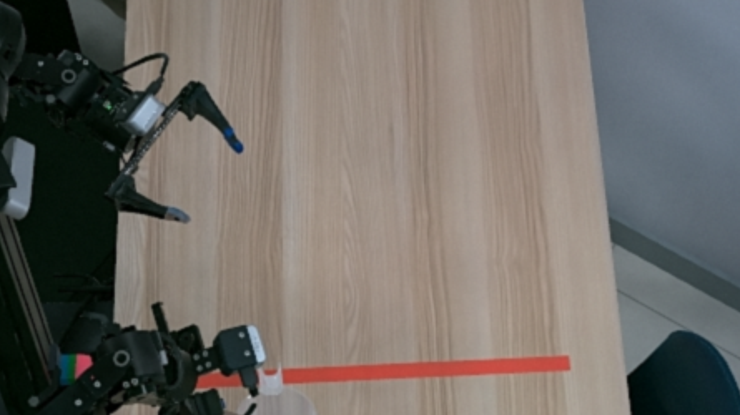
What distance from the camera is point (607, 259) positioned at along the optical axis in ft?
8.255

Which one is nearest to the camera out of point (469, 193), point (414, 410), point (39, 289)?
point (414, 410)

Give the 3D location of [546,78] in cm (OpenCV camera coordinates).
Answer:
(22.5, -16.5, 266.5)

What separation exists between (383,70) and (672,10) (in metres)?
0.441

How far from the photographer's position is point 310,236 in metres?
2.554

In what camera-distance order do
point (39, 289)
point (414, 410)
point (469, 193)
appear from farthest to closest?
point (39, 289), point (469, 193), point (414, 410)

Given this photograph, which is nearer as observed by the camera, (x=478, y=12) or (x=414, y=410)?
(x=414, y=410)

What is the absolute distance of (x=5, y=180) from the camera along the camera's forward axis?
6.908 ft

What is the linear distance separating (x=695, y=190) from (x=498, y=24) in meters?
0.586

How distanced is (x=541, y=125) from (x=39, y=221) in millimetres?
1034

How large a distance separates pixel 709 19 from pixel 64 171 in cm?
112.7

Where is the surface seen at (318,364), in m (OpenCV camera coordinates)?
(-0.061, 0.184, 2.458)

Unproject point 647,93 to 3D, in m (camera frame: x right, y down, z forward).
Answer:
(0.405, -0.166, 3.040)

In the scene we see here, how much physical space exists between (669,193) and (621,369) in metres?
0.817

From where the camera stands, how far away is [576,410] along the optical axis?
2409mm

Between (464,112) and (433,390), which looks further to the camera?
(464,112)

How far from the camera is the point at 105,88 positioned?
7.619ft

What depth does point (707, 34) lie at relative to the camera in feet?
9.328

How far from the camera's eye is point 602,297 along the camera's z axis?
2488mm

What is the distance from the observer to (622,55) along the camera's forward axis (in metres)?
3.006

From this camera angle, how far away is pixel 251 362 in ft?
6.889

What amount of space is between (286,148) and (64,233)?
0.801 metres
